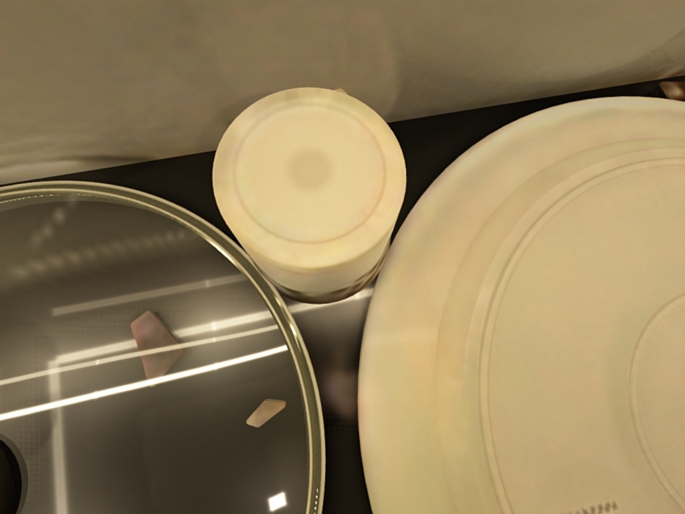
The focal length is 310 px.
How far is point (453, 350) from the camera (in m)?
0.126
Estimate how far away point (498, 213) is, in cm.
14.2
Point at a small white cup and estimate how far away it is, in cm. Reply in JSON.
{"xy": [319, 160], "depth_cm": 8.9}
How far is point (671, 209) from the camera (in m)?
0.139
